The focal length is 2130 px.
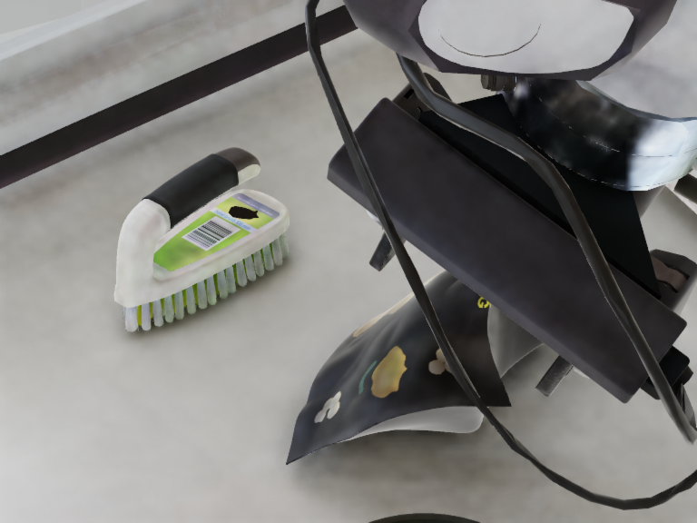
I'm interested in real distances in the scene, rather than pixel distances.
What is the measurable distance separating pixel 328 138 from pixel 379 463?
0.269 metres

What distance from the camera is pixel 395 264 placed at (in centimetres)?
108.4

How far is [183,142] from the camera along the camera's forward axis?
46.42 inches

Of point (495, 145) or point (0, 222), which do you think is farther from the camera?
point (0, 222)

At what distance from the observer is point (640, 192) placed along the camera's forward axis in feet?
2.640

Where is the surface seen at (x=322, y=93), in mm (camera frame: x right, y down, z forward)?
(-15, -96, 1217)

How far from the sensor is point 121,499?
94.8cm

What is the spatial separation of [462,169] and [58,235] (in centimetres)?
39.6

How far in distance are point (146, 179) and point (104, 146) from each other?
0.136 feet

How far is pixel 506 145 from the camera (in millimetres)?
689

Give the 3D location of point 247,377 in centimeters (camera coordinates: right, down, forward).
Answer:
(-4.8, 5.5, 101.4)

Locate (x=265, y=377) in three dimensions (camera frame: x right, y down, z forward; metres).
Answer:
(-0.040, 0.055, 1.014)

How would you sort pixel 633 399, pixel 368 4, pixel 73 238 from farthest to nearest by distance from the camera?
pixel 73 238, pixel 633 399, pixel 368 4

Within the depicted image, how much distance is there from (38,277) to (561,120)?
0.399 meters

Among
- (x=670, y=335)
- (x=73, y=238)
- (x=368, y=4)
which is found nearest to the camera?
(x=368, y=4)

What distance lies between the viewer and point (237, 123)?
119.3cm

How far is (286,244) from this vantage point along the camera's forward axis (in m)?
1.085

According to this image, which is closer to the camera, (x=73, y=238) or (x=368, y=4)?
(x=368, y=4)

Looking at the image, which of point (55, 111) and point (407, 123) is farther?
point (55, 111)

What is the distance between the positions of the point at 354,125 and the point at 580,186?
42.3cm

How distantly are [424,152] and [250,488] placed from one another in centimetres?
24.4

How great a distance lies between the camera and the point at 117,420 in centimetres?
99.1

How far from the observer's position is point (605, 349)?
2.458ft
